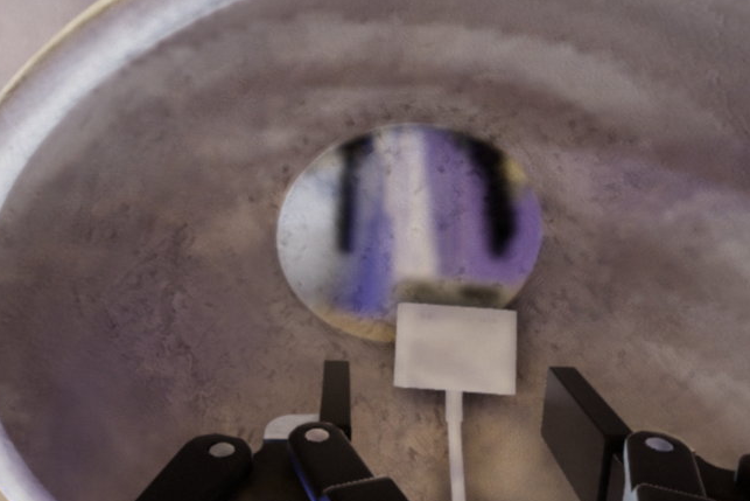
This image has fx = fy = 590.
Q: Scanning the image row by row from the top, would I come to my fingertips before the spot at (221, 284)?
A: no
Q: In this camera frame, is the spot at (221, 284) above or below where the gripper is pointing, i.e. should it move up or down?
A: up
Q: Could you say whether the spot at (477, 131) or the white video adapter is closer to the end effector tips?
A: the white video adapter
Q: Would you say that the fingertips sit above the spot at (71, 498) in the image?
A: yes
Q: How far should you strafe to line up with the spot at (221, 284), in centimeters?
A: left by 6.6 cm
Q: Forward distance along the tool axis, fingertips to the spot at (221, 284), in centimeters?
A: approximately 1.9 cm
